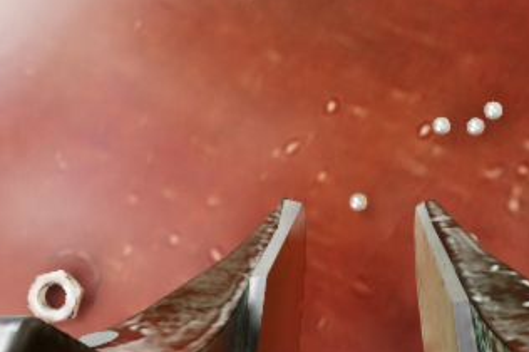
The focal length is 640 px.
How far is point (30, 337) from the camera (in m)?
0.03
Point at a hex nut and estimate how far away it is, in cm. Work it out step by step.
Pixel: (71, 312)
Edge pixels: (32, 288), (78, 303)
Apparent size = sqrt((78 - 32)**2 + (303 - 288)**2) = 48 px
Actual size ~ 1.3 cm
Depth = focal length * actual size / apparent size = 640 * 1.3 / 48 = 17.3 cm
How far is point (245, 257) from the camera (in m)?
0.11
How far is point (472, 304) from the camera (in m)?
0.09
